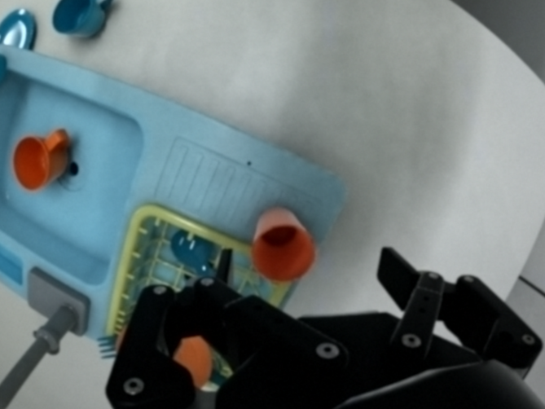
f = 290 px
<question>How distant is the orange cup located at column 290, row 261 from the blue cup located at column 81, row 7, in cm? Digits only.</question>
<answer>36.7</answer>
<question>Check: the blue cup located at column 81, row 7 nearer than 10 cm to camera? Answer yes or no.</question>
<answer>no</answer>
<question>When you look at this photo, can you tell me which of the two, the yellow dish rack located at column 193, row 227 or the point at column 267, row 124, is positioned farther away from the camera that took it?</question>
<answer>point at column 267, row 124</answer>
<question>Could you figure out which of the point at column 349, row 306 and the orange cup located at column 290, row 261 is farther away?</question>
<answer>point at column 349, row 306</answer>
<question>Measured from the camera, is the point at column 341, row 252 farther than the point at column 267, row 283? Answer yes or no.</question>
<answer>yes</answer>
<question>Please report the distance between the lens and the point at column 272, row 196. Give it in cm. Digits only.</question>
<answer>22.7</answer>
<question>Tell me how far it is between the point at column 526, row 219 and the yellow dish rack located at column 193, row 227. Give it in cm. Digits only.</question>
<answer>50.4</answer>
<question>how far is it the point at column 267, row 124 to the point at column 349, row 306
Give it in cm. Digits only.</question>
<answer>25.5</answer>
